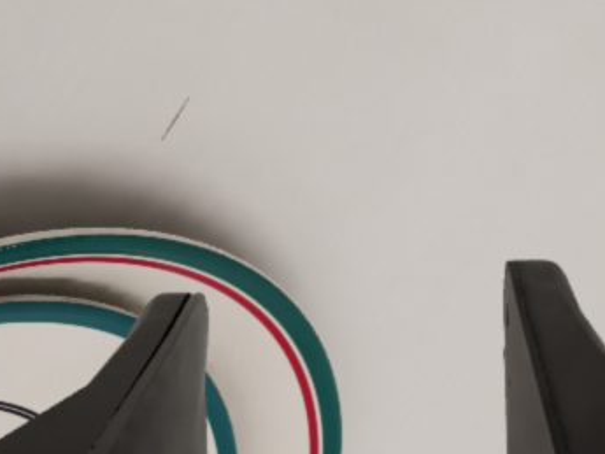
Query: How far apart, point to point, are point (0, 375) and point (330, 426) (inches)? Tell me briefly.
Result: I get 3.9 in.
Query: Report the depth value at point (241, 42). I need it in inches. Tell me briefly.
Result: The depth is 14.1 in.
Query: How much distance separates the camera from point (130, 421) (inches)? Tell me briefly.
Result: Looks like 5.1 in.
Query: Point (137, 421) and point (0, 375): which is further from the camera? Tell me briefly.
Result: Farther: point (0, 375)
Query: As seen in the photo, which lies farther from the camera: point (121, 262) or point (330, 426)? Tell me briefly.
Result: Point (330, 426), it's more distant.
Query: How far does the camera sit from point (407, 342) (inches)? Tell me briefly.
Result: Roughly 17.8 in from the viewpoint.
